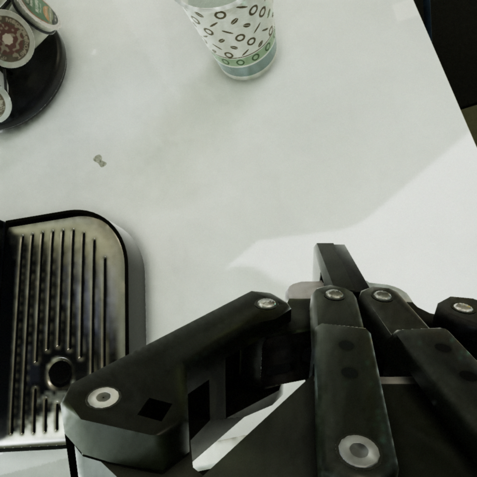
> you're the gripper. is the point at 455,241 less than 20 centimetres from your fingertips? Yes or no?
no
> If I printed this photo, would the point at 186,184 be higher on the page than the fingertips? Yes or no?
yes
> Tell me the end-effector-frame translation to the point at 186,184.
8.5 centimetres to the left, 4.6 centimetres down and 29.0 centimetres forward
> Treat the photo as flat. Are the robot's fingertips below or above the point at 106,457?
above
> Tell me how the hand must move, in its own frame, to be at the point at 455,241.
14.2 centimetres to the right, 7.1 centimetres down and 20.7 centimetres forward
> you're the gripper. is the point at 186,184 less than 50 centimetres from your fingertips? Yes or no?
yes
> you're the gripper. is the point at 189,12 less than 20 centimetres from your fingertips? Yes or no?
no
